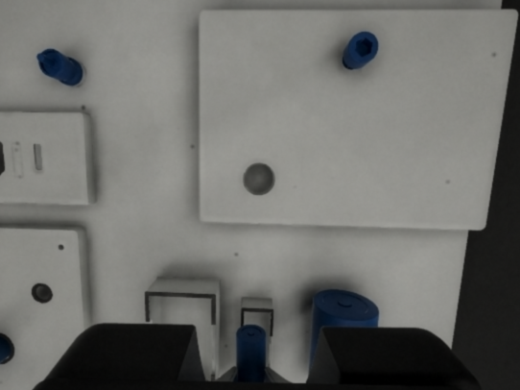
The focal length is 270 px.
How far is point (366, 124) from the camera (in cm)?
13.7
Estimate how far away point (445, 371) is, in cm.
3.8
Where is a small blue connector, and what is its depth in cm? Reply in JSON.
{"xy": [53, 64], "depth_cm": 13.8}
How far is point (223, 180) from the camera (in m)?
0.14
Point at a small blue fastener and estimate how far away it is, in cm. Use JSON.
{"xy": [357, 56], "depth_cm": 11.9}
